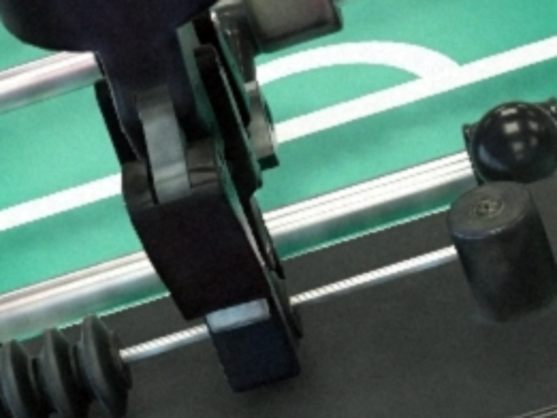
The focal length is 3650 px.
[request] Estimate depth: the black disc at pixel 109,382. I need it in centimetres. A rough figure will do.
[reply] 106 cm or so.
[request] Does the gap between the lens and the score counter at pixel 517,269 exceed 150 cm?
[reply] No.
[request] how far away is point 553,380 from the camera in this shot
I need it in centimetres. A rough figure will do.
[reply] 103 cm.
[request] point 146,367 further than 60 cm from cam
[reply] Yes.
[request] How far is point 408,286 from me, looking through this camera? I need it in centimetres. A rough figure will do.
[reply] Roughly 109 cm.
